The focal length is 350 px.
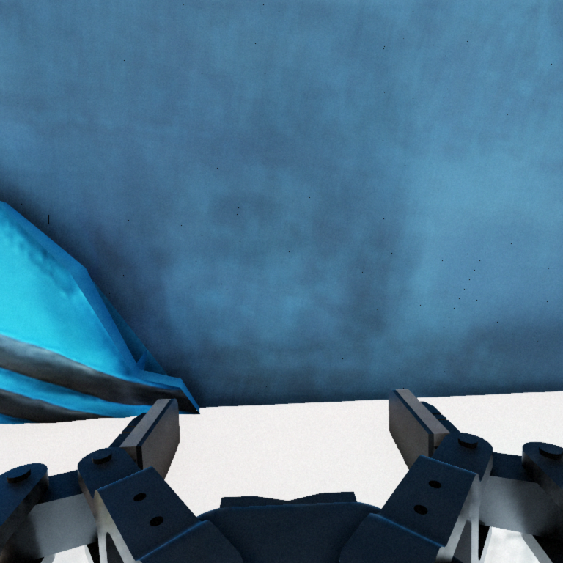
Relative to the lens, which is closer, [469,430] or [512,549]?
[512,549]

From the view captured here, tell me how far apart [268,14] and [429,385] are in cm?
17.3

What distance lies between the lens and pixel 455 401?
159 mm

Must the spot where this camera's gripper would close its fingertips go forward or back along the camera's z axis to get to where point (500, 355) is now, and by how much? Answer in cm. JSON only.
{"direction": "forward", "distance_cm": 2.0}

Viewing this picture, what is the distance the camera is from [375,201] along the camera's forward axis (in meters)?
0.145

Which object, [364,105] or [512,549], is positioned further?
[364,105]

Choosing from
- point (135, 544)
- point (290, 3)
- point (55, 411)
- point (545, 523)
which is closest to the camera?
point (135, 544)

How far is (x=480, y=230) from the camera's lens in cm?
14.9

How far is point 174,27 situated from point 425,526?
0.163m

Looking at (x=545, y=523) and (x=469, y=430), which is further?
(x=469, y=430)

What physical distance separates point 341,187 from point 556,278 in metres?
0.107

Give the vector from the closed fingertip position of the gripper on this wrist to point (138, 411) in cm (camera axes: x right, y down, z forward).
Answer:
(-6.6, 0.4, 1.0)

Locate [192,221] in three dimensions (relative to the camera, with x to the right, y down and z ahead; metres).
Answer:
(-0.037, -0.025, 0.146)

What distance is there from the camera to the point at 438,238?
0.492 feet

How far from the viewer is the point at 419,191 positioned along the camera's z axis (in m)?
0.144

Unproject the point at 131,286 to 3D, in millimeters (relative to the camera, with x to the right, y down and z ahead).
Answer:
(-66, 2, 153)

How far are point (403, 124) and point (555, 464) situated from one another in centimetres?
12.0

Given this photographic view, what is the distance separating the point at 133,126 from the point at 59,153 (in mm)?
32

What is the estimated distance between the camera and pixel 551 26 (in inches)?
5.05

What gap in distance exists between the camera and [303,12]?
0.125 m

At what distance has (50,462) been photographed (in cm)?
13.3

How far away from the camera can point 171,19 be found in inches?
4.92

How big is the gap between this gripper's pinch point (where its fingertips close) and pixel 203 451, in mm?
35

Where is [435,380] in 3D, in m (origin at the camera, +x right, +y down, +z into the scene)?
(0.075, 0.048, 0.170)

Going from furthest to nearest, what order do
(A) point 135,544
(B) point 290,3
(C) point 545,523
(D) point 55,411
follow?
(D) point 55,411 > (B) point 290,3 > (C) point 545,523 > (A) point 135,544

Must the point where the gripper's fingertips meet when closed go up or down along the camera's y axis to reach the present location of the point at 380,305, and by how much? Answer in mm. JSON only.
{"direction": "up", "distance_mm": 44}

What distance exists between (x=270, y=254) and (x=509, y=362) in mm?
127
